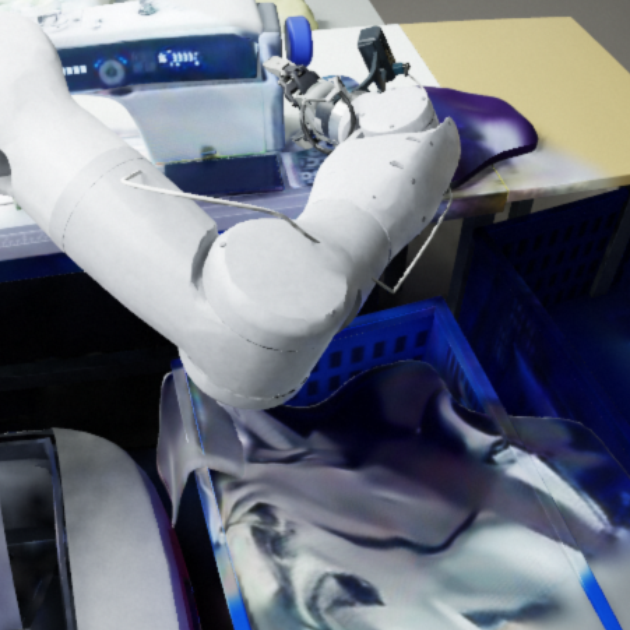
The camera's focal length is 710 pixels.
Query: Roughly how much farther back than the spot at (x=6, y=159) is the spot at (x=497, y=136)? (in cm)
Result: by 46.4cm
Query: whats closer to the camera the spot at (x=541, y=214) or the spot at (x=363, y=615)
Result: The closer one is the spot at (x=363, y=615).
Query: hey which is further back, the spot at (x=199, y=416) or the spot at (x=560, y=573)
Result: I think the spot at (x=199, y=416).
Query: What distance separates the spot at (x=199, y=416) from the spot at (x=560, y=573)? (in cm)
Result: Close to 49.4cm.
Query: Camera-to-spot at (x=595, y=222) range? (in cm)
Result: It's about 123.3cm away.
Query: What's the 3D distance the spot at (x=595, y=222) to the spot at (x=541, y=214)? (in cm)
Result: About 15.7cm apart.
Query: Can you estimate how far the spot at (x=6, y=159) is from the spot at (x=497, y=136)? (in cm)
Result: Looks like 70.6cm.
